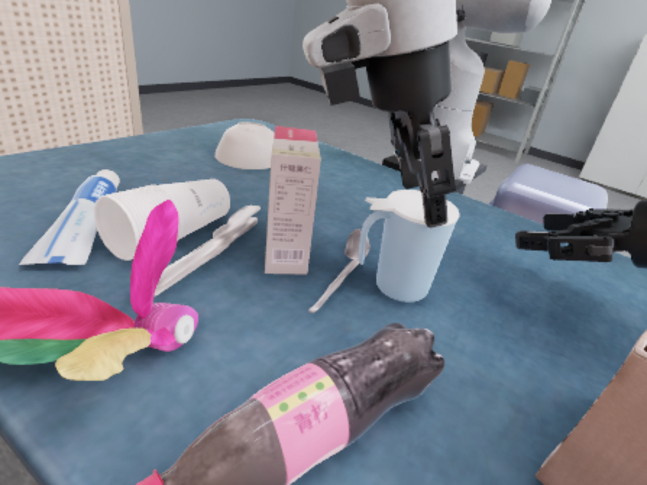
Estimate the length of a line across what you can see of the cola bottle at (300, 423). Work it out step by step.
Real size ≈ 5.9 cm
Endpoints: (273, 382), (324, 458)
Size in the image = √((324 − 273)² + (458 − 382)²) = 92 px
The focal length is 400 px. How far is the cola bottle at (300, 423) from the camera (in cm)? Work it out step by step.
Depth = focal length × real size / size in the image = 400 × 5.9 / 92 = 25.7 cm
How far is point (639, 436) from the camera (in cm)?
23.8
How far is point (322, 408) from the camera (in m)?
0.259
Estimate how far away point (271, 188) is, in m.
0.421
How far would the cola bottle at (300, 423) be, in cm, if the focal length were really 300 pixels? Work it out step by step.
Depth = focal length × real size / size in the image = 300 × 5.9 / 92 = 19.2 cm
